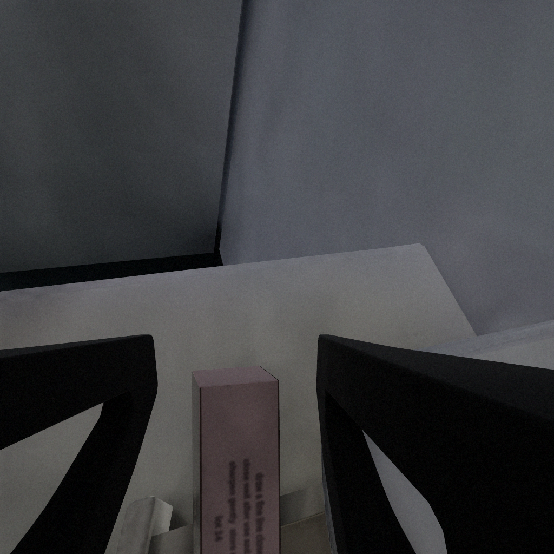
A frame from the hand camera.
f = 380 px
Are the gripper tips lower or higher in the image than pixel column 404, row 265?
Lower

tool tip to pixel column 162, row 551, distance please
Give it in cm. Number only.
7

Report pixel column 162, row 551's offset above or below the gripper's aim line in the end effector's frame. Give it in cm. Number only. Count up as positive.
-6

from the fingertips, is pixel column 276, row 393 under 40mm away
Yes

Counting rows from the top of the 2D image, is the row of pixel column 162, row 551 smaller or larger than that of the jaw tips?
Larger

